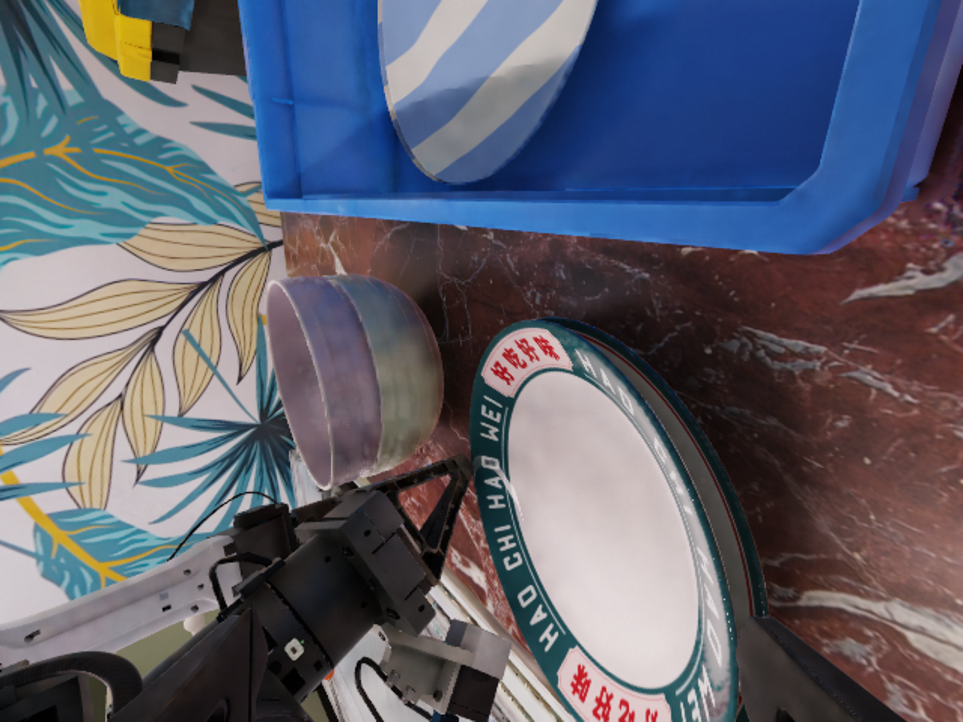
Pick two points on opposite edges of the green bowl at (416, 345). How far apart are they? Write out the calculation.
Actual span ~ 13.0 cm
Edge pixels: (375, 278), (409, 458)
Span in the image = sqrt((409 - 375)**2 + (458 - 278)**2) = 183 px
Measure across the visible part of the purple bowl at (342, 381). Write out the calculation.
Actual span ~ 14.1 cm
Edge pixels: (300, 275), (352, 481)
Span in the image = sqrt((352 - 300)**2 + (481 - 275)**2) = 212 px
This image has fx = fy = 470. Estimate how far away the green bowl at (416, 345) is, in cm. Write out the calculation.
Depth = focal length * actual span / span in the image = 470 * 13.0 / 183 = 33.4 cm
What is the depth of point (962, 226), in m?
0.13
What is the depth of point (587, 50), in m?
0.21
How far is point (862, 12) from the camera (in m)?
0.06
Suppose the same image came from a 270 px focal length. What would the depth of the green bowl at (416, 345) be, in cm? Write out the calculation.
Depth = focal length * actual span / span in the image = 270 * 13.0 / 183 = 19.2 cm
